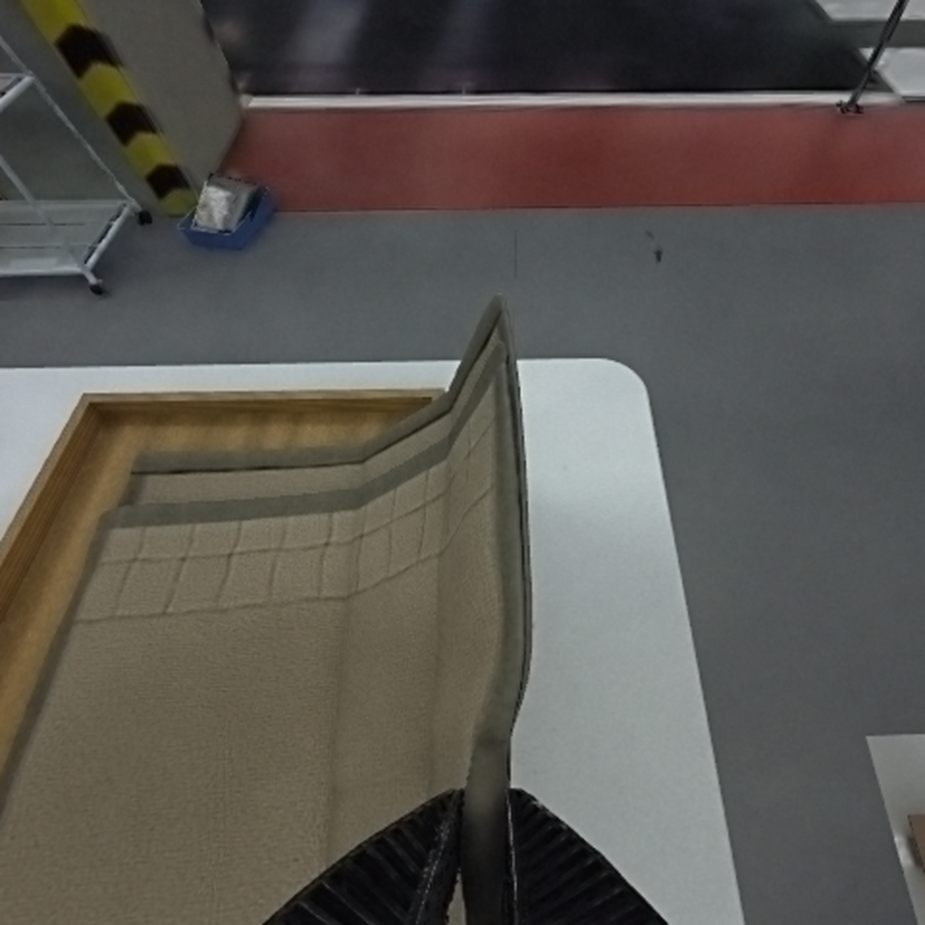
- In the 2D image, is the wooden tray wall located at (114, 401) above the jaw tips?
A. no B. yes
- B
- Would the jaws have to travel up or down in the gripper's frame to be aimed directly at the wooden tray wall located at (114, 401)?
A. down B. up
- B
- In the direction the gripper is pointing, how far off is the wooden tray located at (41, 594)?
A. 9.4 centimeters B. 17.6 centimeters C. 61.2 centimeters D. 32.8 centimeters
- B
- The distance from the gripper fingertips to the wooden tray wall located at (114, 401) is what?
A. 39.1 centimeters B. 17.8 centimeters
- A
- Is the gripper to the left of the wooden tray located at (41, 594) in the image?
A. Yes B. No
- B
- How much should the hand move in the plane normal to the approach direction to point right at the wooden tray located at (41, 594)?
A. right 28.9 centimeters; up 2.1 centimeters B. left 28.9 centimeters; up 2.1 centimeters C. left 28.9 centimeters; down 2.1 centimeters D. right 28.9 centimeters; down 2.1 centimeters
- C
